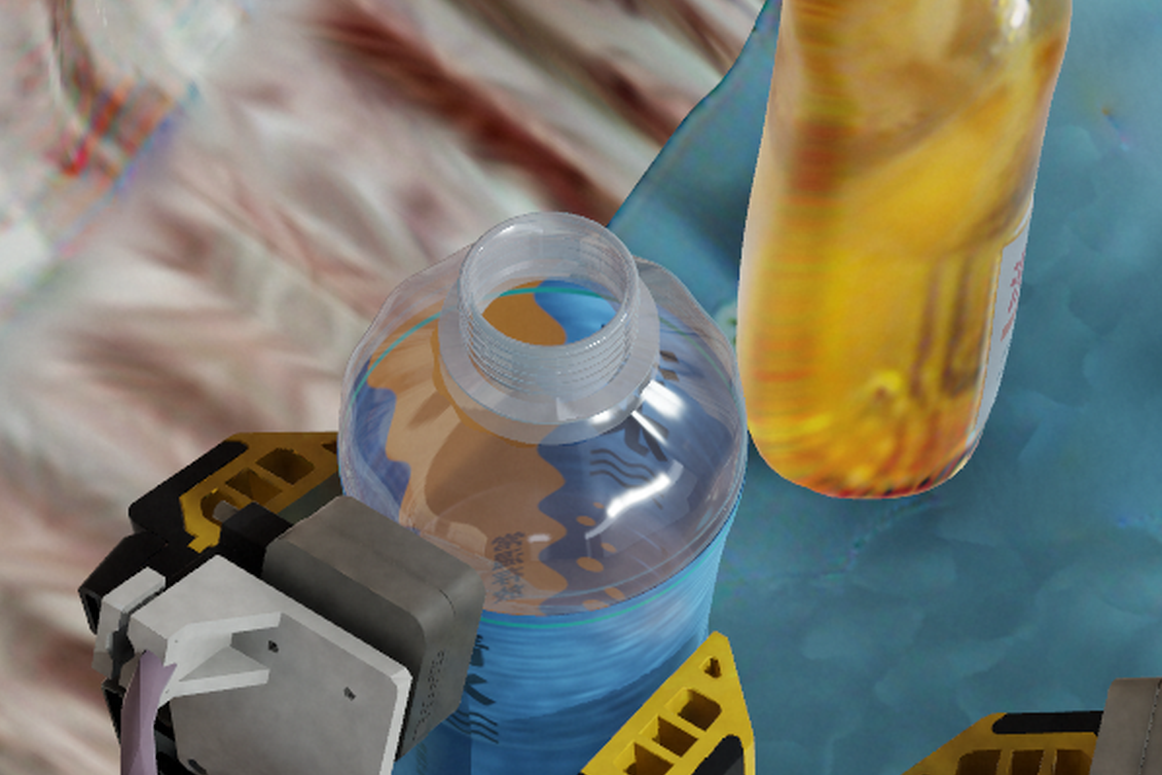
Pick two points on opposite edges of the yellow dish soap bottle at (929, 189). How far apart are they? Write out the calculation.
Physical size ~ 7.3 cm
Opposite edges: (757, 164), (1033, 205)
Size in the image = sqrt((1033 - 757)**2 + (205 - 164)**2) = 279 px
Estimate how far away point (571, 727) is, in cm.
88.9
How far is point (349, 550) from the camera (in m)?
0.801
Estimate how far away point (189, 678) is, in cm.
80.0
